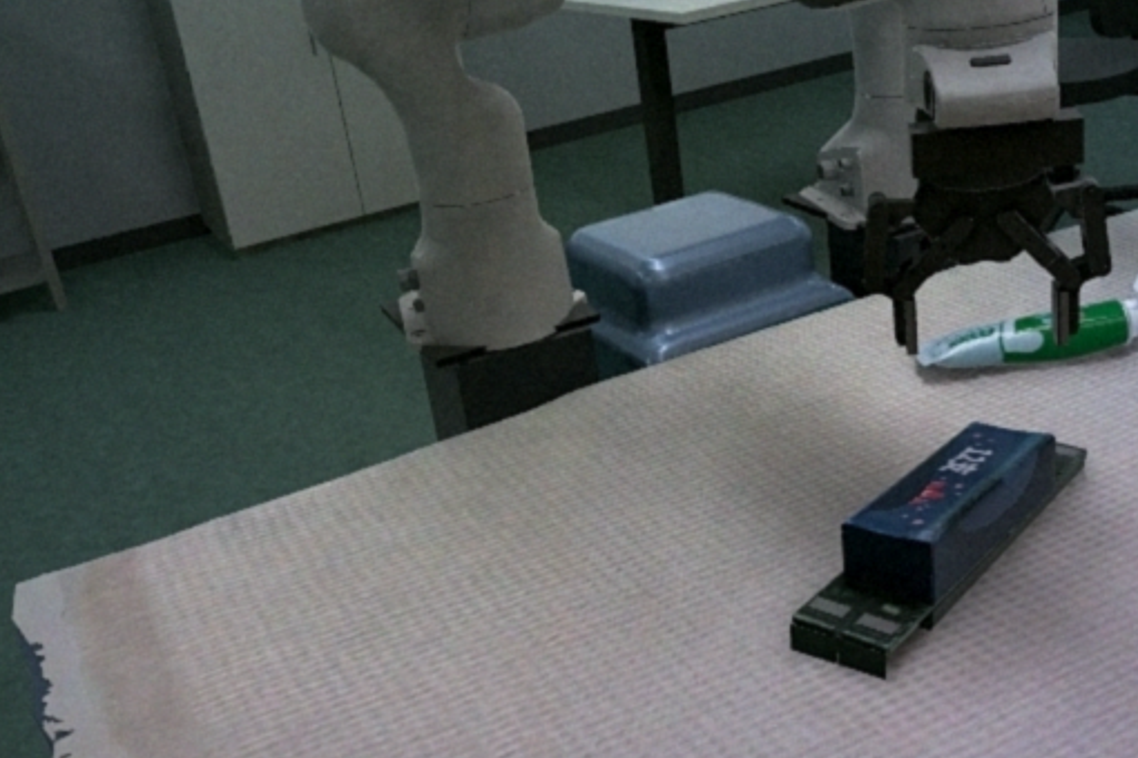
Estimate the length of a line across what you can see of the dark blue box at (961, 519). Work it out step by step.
True size ~ 6.8 cm
Edges: (912, 468), (990, 550)
Size in pixels = sqrt((990 - 912)**2 + (550 - 468)**2) = 113 px
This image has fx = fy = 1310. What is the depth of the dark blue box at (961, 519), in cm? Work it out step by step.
Depth = focal length * true size / size in pixels = 1310 * 6.8 / 113 = 78.8 cm
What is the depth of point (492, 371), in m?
1.24
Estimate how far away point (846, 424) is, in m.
1.00
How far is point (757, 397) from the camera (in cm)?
106.0
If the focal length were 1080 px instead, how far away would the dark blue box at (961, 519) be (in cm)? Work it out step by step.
Depth = focal length * true size / size in pixels = 1080 * 6.8 / 113 = 65.0 cm
